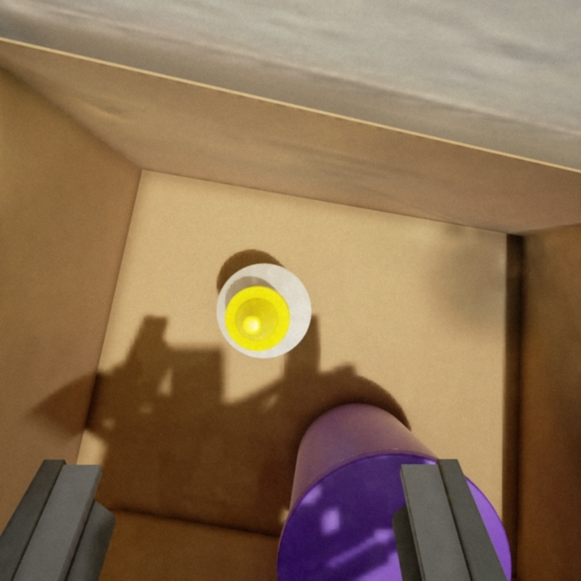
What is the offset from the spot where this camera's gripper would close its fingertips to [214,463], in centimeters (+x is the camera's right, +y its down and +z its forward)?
(-3.3, 5.3, 16.8)

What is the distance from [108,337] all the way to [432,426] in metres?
0.18

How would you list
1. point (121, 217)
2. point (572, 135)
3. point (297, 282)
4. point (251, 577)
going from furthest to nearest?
1. point (121, 217)
2. point (251, 577)
3. point (297, 282)
4. point (572, 135)

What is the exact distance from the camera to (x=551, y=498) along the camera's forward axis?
0.25 metres

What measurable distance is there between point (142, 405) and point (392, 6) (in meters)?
0.24

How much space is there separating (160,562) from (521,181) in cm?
22.2

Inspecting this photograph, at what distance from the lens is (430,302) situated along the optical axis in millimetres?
289

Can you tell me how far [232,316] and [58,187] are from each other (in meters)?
0.09

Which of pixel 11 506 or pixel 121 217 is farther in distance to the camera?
pixel 121 217

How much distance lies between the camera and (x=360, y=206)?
0.931 ft

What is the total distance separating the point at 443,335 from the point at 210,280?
5.06 inches

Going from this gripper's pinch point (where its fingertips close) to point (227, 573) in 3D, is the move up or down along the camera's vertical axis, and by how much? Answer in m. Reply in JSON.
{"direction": "down", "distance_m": 0.091}

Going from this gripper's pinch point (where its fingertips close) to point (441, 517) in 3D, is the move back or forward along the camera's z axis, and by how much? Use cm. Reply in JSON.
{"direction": "back", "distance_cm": 2.2}

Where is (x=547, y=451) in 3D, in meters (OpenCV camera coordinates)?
(0.123, 0.077, 0.258)

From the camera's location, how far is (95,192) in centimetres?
23.2

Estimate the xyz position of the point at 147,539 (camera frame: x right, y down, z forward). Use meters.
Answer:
(-0.071, 0.123, 0.267)

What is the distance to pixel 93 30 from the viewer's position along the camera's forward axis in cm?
13.6

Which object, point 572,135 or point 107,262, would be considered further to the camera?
point 107,262

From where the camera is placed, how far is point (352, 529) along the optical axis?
0.598 ft

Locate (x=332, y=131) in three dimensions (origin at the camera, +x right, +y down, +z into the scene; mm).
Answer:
(12, -45, 154)

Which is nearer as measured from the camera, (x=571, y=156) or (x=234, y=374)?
(x=571, y=156)

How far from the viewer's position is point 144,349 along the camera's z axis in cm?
29.0

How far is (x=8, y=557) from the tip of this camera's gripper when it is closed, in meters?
0.05

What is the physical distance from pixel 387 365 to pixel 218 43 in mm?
200

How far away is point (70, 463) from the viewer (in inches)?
11.09

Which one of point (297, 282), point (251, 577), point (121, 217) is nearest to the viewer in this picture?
point (297, 282)

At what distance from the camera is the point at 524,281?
11.23 inches
